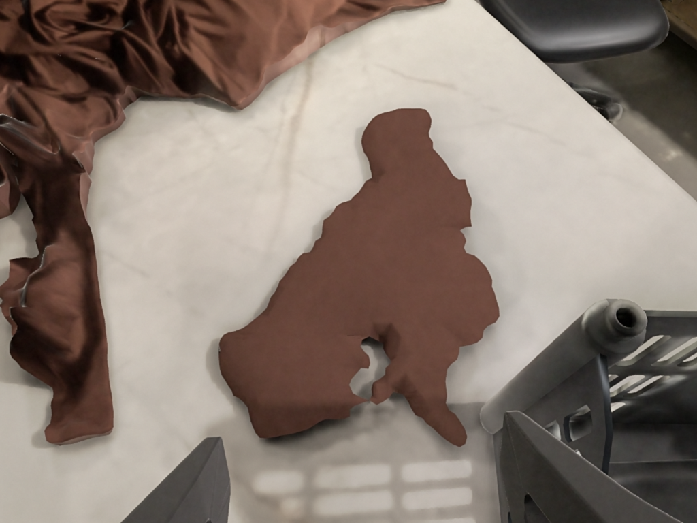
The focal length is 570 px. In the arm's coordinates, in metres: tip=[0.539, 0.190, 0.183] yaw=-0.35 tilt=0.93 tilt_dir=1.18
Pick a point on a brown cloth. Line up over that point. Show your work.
Brown cloth: pixel (416, 285)
Spot straight below the gripper: (342, 513)
Gap right in the picture ~ 0.055 m
Gap up in the picture ~ 0.133 m
Picture right, in the arm's axes = (cos(yaw), sin(yaw)) = (cos(-0.35), sin(-0.35)) = (0.939, -0.343)
Picture up, in the arm's axes = (-sin(yaw), cos(yaw)) = (0.343, 0.939)
Move = gap right * picture right + gap up * picture up = 0.055 * (0.939, -0.343) + 0.133 * (0.343, 0.939) = (0.097, 0.106) m
New position = tip + move = (0.539, 0.190) + (0.097, 0.106) = (0.636, 0.296) m
Length of the move = sqrt(0.097**2 + 0.106**2) = 0.144 m
Lined up already (within 0.02 m)? 0.144 >= 0.02, so no
